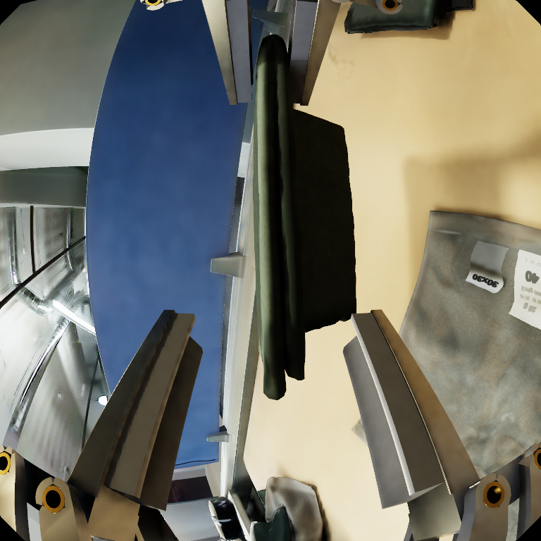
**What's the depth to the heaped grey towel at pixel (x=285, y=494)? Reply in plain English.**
Roughly 0.403 m.

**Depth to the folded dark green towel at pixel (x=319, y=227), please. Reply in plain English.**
The folded dark green towel at pixel (x=319, y=227) sits about 0.166 m away.

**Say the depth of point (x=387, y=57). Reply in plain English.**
Maybe 0.224 m.

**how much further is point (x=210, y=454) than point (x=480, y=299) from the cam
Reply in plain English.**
0.558 m behind.

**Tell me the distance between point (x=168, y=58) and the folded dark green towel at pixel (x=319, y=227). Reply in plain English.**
0.482 m or so.

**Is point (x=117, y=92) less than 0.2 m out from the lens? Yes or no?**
no

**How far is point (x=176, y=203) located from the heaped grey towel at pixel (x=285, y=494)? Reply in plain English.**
~0.662 m

